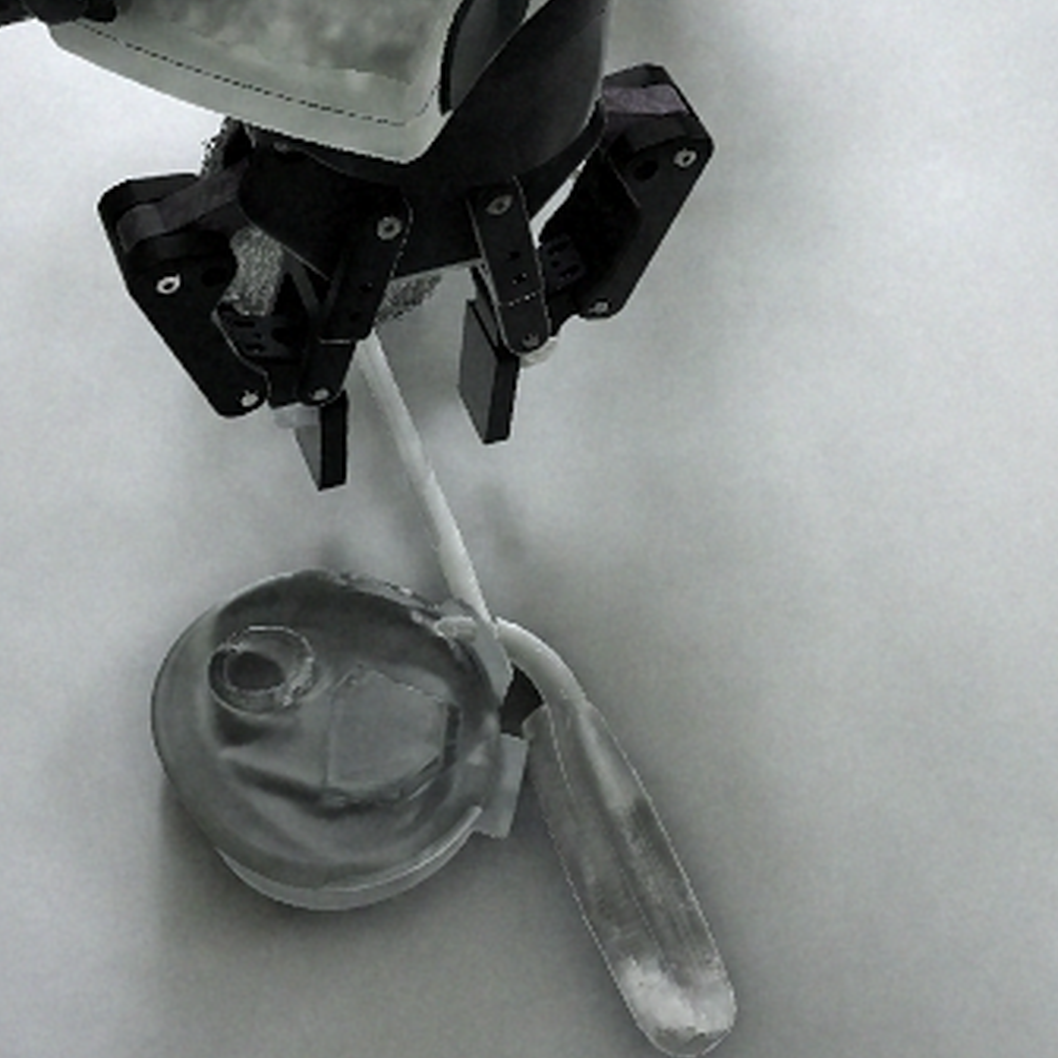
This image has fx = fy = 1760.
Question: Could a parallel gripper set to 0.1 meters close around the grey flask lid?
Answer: yes

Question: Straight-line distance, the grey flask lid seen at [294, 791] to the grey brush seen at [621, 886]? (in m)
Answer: 0.08 meters

